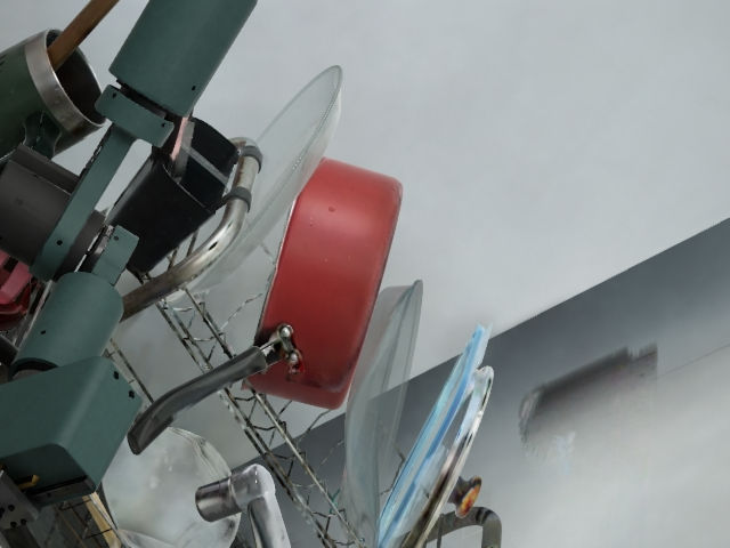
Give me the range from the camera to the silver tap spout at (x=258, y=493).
5.7 feet.
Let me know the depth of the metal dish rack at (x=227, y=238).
6.7 feet.
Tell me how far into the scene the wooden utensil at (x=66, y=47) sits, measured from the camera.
6.8 feet.
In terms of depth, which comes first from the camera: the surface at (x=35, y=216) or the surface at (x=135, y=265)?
The surface at (x=35, y=216).
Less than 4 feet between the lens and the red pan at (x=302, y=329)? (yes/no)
No.
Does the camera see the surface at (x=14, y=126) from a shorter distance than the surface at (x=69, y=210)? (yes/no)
No.
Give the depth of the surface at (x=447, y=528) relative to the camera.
7.7 feet.
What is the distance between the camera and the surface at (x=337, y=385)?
6.9 feet.
